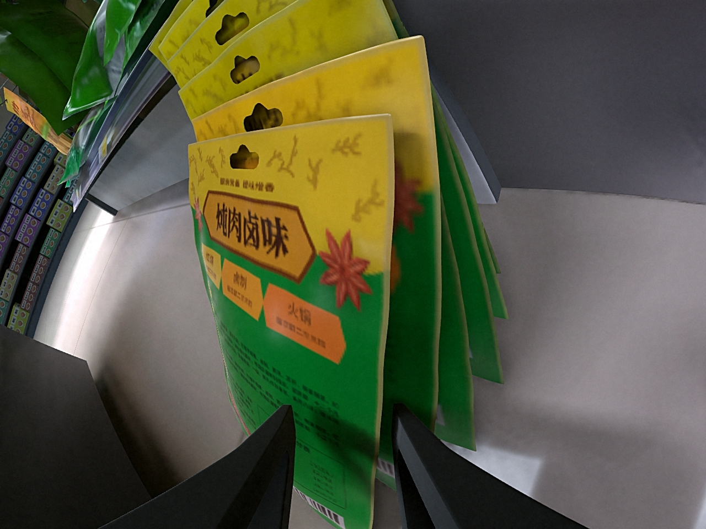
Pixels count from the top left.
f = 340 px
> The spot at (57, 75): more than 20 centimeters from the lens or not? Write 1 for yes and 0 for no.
1
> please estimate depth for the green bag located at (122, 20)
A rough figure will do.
The depth of the green bag located at (122, 20) is 22 centimeters.
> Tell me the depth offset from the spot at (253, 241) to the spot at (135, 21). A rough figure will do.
Depth-wise, the spot at (135, 21) exceeds the spot at (253, 241) by 9 centimeters.
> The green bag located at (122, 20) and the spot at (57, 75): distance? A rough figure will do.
Measured point to point, the green bag located at (122, 20) and the spot at (57, 75) are 36 centimeters apart.
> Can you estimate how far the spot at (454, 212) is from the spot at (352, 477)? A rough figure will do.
As the crow flies, the spot at (352, 477) to the spot at (454, 212) is 9 centimeters.
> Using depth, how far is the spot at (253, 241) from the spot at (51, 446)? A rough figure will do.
Taking depth into account, the spot at (253, 241) and the spot at (51, 446) are 28 centimeters apart.
